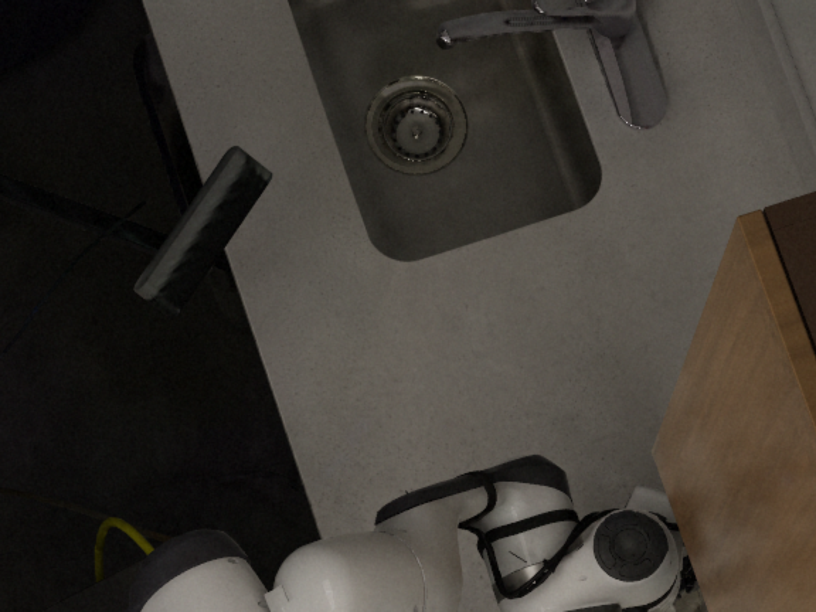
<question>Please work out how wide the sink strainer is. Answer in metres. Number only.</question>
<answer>0.08</answer>
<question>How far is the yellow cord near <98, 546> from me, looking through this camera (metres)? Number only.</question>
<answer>3.91</answer>
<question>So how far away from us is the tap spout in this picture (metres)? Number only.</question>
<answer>3.70</answer>
